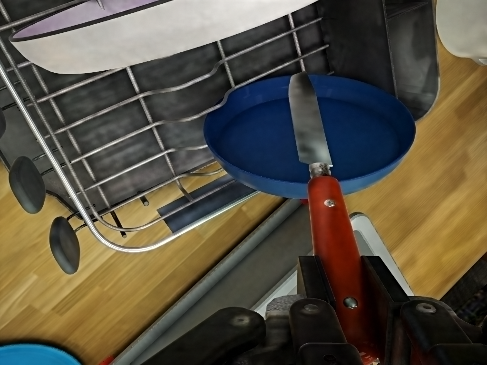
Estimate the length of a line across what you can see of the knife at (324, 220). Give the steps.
True span ≈ 1.6 cm
Edge pixels: (311, 224), (348, 214)
Apparent span = √((348 − 311)² + (224 − 214)²) = 38 px
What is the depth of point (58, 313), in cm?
49.7
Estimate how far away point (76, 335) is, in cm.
51.5
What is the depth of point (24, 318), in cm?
48.1
